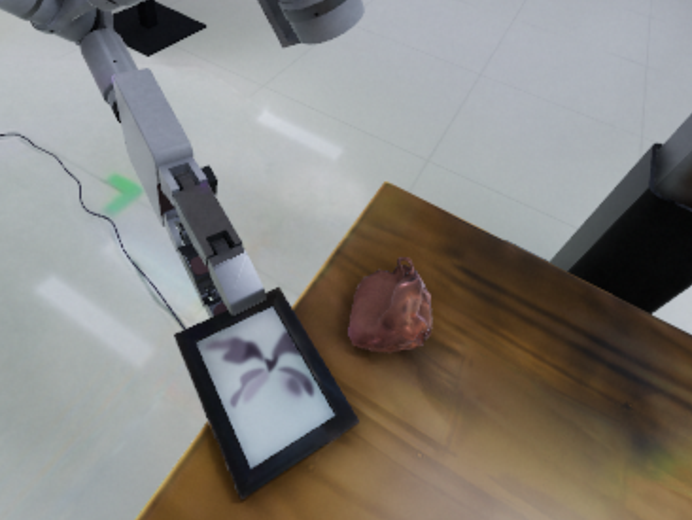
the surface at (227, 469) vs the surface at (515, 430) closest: surface at (227, 469)
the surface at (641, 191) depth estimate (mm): 657
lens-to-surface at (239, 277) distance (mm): 398
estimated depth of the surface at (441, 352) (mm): 498
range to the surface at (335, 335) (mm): 487
